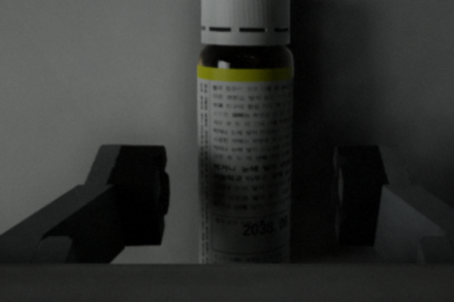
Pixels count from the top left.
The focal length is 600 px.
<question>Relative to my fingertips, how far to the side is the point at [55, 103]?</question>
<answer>Left: 5.3 cm</answer>
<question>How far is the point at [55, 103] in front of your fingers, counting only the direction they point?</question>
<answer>2.3 cm</answer>
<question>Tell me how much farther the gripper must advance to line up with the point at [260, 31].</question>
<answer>0.9 cm</answer>
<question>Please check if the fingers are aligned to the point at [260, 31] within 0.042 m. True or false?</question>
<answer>True</answer>
